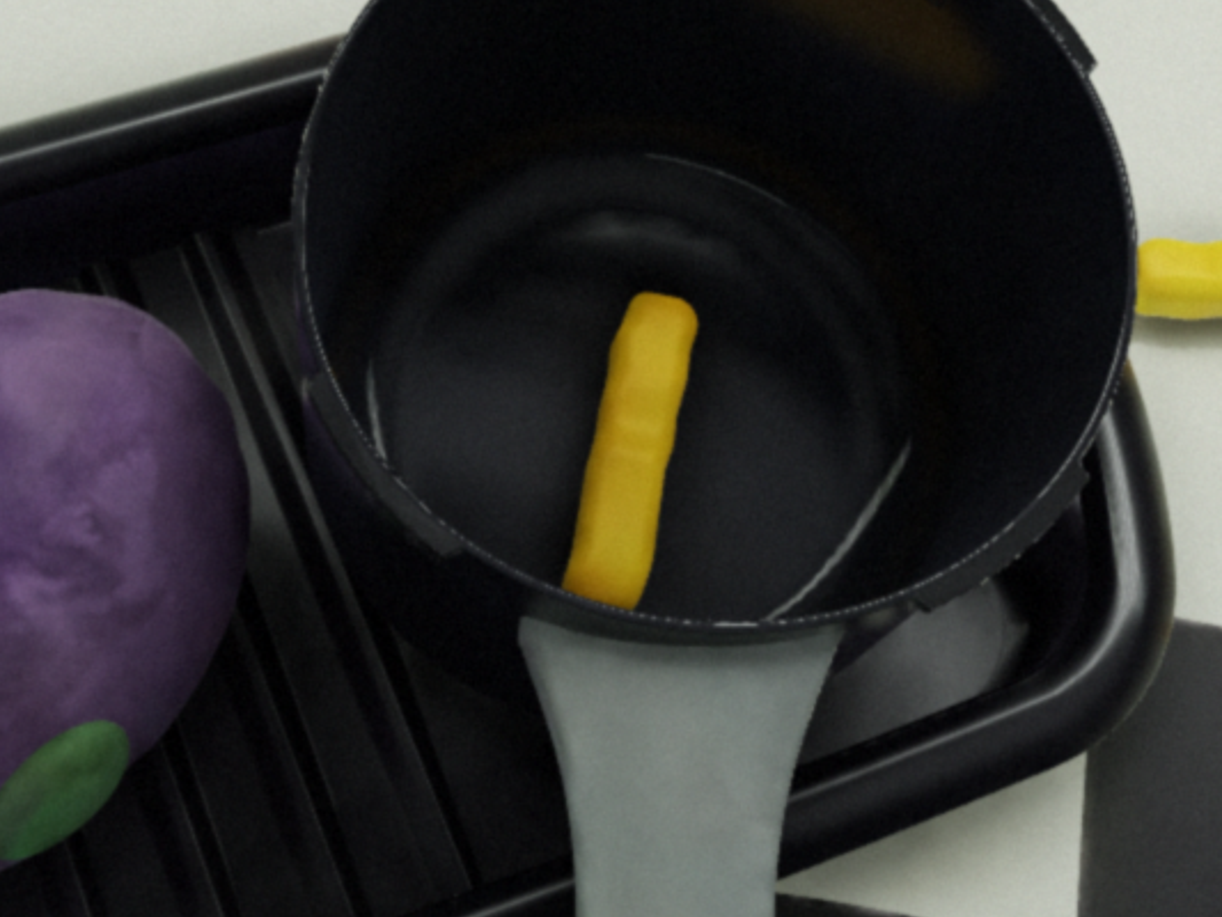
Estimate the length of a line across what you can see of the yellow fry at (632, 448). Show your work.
True size ≈ 1.2 cm
Edge pixels: (594, 441), (669, 456)
Size in the image = √((669 - 594)² + (456 - 441)²) = 76 px
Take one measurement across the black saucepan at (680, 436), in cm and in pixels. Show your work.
True size ≈ 10.5 cm
Edge pixels: (291, 240), (976, 586)
Size in the image = √((976 - 291)² + (586 - 240)²) = 767 px
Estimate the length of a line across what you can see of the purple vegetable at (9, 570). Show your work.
True size ≈ 7.7 cm
Edge pixels: (9, 291), (9, 866)
Size in the image = 866 - 291 = 575 px
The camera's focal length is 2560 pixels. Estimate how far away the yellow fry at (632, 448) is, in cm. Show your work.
Depth = focal length · true size / size in the image = 2560 · 1.2 / 76 = 40.4 cm
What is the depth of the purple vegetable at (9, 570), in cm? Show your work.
Depth = focal length · true size / size in the image = 2560 · 7.7 / 575 = 34.3 cm
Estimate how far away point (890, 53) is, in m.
0.395
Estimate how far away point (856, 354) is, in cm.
42.8
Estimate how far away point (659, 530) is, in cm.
41.1
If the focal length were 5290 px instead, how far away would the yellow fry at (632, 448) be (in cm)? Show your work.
Depth = focal length · true size / size in the image = 5290 · 1.2 / 76 = 83.5 cm
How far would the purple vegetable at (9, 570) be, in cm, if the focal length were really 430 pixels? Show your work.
Depth = focal length · true size / size in the image = 430 · 7.7 / 575 = 5.8 cm
